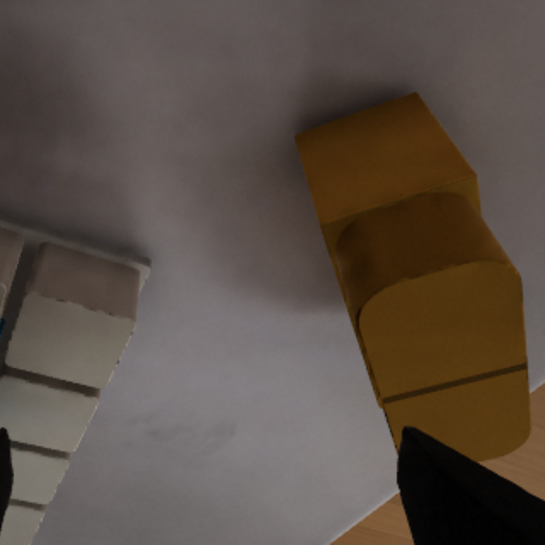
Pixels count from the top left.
EE vertical move in image to aim at the yellow block at column 467, row 304: up
Wrist image vertical direction from the tool axis for point column 458, row 286: up
TCP correction for point column 315, row 26: right 0.9 in and up 2.7 in
